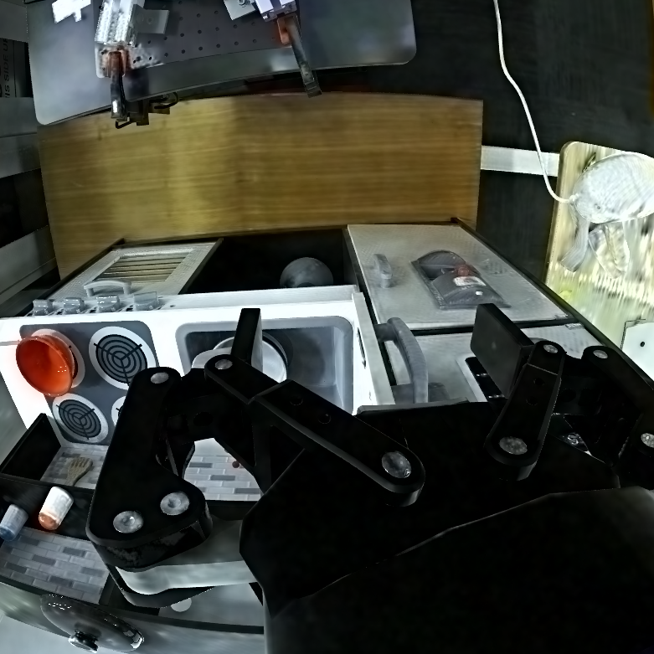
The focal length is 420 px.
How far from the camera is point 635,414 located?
0.301 feet

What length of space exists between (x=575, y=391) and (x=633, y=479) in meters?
0.044

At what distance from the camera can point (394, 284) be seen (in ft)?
2.022

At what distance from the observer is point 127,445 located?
0.080 metres

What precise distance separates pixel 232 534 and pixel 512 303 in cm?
56.4

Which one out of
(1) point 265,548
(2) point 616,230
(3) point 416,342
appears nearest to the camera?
(1) point 265,548

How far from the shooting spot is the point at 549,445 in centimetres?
8.5

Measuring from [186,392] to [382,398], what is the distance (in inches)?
4.71

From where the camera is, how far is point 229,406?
112mm

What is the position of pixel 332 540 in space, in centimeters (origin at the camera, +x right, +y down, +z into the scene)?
(0.1, 3.7, 6.5)

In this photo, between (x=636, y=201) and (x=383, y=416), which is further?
(x=636, y=201)

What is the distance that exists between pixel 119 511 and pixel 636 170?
32.49 inches

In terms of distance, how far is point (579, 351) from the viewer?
438 mm

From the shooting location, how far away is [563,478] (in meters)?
0.076

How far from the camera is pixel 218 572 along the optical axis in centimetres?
6.7

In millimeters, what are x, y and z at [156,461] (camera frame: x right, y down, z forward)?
(-34, 28, 77)

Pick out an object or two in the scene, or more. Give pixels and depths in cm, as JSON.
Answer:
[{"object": "red bowl", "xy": [48, 359], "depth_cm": 58.9}, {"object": "glass pot lid", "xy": [61, 611], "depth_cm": 28.5}, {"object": "microwave door", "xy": [414, 366], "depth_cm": 25.0}, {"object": "shaker", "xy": [48, 516], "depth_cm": 40.4}]

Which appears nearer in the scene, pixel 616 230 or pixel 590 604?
pixel 590 604
